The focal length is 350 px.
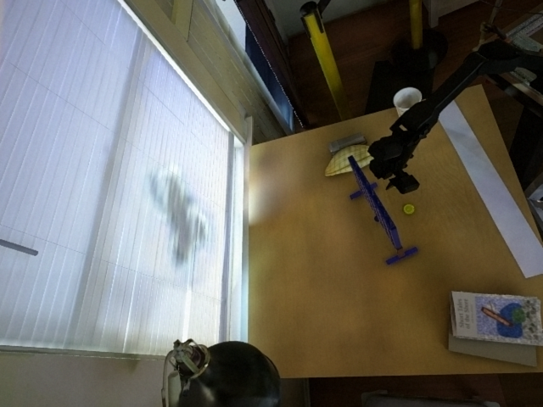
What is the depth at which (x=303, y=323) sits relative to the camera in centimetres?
112.1

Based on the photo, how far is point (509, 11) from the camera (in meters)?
2.149

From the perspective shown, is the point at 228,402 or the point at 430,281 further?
the point at 430,281

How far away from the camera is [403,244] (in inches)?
43.31

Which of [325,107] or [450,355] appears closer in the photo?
[450,355]

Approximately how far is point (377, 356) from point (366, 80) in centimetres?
188.1

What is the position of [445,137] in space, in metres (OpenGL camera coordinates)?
(0.589, 0.223, -1.190)

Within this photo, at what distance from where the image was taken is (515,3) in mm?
2155

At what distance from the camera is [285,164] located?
1405 millimetres

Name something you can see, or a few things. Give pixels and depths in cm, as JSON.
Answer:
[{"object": "white strip", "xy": [510, 220], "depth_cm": 101.1}, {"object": "blue board", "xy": [356, 170], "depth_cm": 101.6}, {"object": "book", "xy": [506, 348], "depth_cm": 87.4}]

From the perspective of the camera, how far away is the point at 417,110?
0.898 m

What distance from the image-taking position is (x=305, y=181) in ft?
4.382

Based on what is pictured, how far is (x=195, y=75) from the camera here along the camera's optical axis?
49.19 inches

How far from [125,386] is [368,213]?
853 millimetres

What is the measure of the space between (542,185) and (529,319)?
485mm

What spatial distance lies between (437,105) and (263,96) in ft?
3.965

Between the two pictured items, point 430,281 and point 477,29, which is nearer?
point 430,281

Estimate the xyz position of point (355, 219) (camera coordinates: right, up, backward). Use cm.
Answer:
(28.8, -5.3, -119.5)
